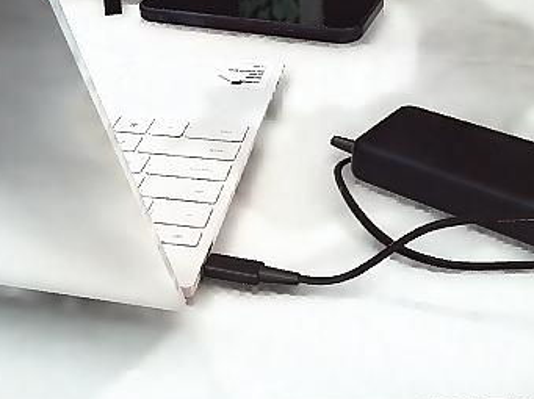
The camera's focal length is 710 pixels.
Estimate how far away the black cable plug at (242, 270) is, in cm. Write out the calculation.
Physical size: about 3.6 cm
Edges: (205, 264), (298, 280)
Apparent size = sqrt((298 - 205)^2 + (280 - 264)^2) = 94 px
Depth = focal length * physical size / apparent size = 710 * 3.6 / 94 = 27.2 cm
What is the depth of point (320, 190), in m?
0.327
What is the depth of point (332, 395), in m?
0.232
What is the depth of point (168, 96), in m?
0.395
